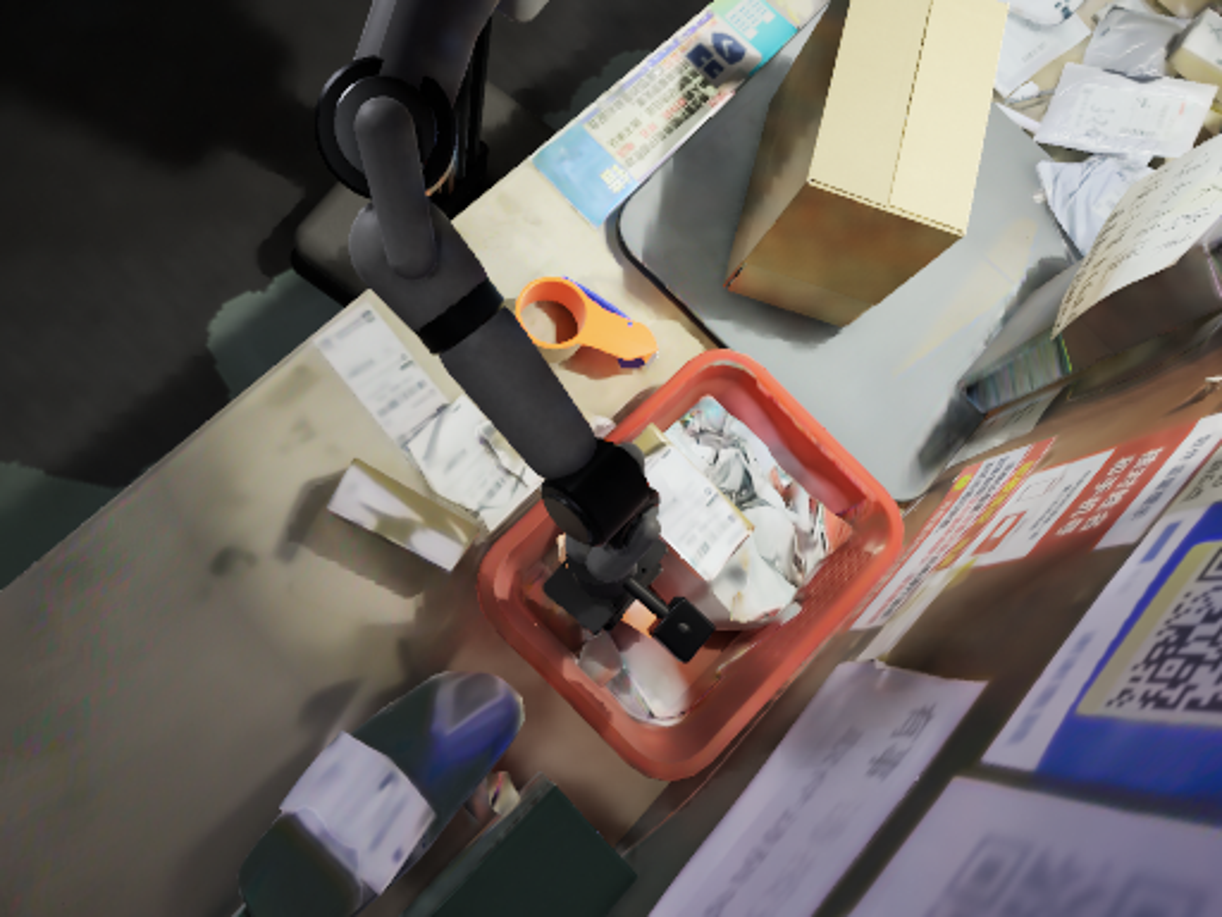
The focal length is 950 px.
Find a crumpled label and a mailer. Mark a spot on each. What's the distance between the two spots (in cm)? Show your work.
Crumpled label: pixel (468, 462), depth ~ 101.5 cm
Mailer: pixel (344, 820), depth ~ 81.7 cm
Gap across the image ~ 31.7 cm
Depth gap = 101.5 - 81.7 = 19.8 cm
Distance = sqrt(gap across the image**2 + depth gap**2) = sqrt(31.7**2 + 19.8**2) = 37.4 cm
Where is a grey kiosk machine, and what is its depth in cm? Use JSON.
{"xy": [1144, 256], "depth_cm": 79.7}
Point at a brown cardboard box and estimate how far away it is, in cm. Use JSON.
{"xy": [838, 201], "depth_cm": 85.8}
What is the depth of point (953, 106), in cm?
88.7
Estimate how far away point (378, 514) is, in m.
0.933
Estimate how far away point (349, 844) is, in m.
0.808
